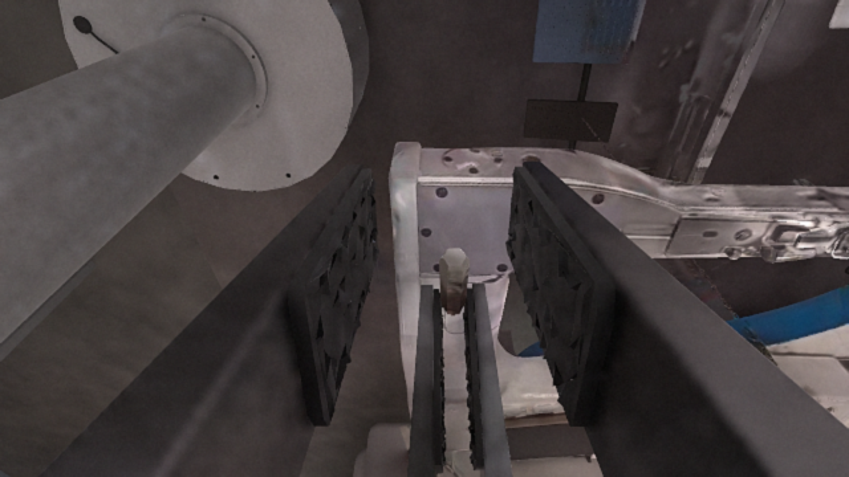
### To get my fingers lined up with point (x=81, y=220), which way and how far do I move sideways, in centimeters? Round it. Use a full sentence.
Centering the tool tip on point (x=81, y=220) calls for a sideways translation of 33 centimeters to the left.

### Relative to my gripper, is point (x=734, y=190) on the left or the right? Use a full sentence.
With respect to the fingers, point (x=734, y=190) is located on the right.

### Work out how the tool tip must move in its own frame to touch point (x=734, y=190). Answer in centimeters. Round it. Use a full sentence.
In the gripper's own frame, the offset from the fingertips to point (x=734, y=190) is 21 centimeters to the right, 6 centimeters down and 19 centimeters forward.

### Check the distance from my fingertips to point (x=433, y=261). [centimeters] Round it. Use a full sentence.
From the fingertips, the distance to point (x=433, y=261) comes to 22 centimeters.

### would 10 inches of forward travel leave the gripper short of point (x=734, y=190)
nope

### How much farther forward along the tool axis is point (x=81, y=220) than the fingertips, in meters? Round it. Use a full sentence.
The approach depth from the fingertips to point (x=81, y=220) is about 0.24 meters.

